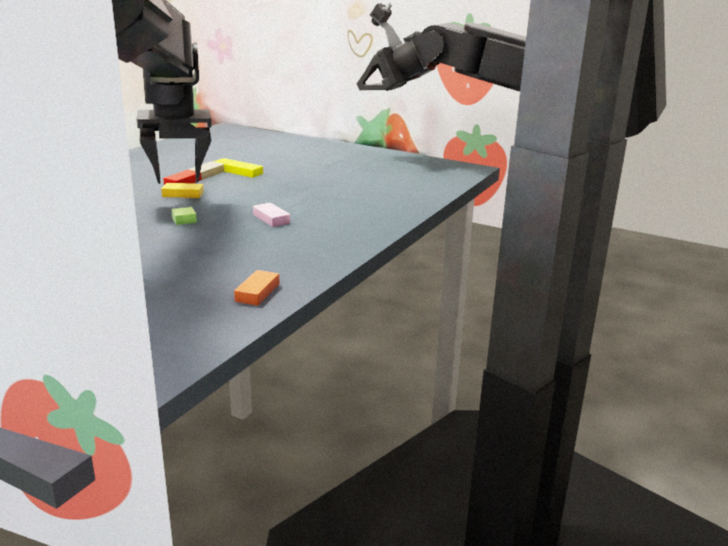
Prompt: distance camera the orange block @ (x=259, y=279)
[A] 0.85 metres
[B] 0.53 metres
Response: [A] 0.85 metres

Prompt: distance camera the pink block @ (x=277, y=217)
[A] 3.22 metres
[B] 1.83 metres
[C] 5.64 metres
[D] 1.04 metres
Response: [D] 1.04 metres

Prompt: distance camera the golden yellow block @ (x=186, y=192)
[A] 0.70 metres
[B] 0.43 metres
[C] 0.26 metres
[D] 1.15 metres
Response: [D] 1.15 metres

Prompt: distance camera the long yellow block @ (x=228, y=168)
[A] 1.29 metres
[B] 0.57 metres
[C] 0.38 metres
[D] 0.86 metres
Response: [A] 1.29 metres

